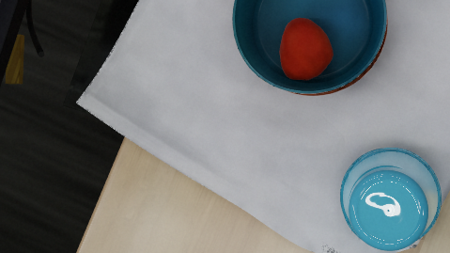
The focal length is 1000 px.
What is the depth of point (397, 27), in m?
0.838
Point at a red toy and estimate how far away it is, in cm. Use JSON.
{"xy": [303, 40], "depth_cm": 77.1}
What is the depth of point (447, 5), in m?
0.839
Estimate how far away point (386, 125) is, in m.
0.827
